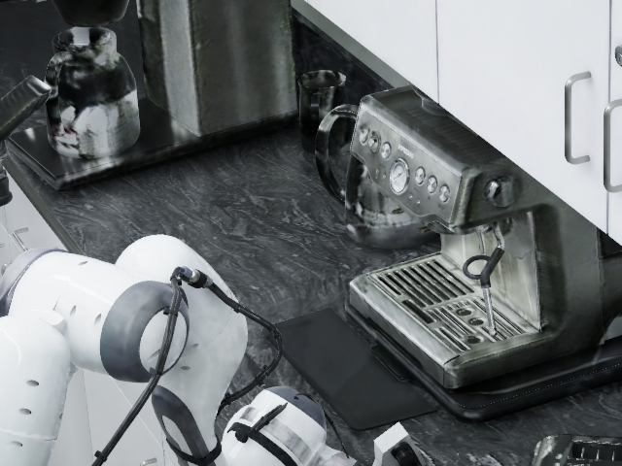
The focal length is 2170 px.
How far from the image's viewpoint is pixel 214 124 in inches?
146.09

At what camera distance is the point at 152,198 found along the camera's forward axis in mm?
3578

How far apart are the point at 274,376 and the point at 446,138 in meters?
0.428

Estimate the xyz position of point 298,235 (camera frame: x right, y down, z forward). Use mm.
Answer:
(-19, 4, 3431)

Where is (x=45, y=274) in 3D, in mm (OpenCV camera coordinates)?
(-271, 42, 2208)

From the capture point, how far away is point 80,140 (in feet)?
11.908

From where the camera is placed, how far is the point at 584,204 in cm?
242.5

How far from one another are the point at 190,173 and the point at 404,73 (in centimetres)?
91.3

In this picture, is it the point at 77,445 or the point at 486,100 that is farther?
the point at 77,445

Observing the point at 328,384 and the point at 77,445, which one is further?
the point at 77,445

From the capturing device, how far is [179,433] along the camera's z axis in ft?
7.826

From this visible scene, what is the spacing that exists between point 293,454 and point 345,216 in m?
0.968

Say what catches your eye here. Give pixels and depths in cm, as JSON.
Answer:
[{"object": "black mat", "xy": [373, 405], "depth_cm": 295.7}, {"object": "carafe", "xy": [74, 115], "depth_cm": 361.0}, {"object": "metal coffee machine component", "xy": [462, 320], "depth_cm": 301.1}]

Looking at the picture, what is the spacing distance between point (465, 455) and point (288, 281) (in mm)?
559

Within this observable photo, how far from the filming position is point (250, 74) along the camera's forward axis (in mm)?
3709

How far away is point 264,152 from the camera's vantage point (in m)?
3.714

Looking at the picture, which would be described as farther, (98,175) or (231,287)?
(98,175)

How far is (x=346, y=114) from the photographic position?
11.085 feet
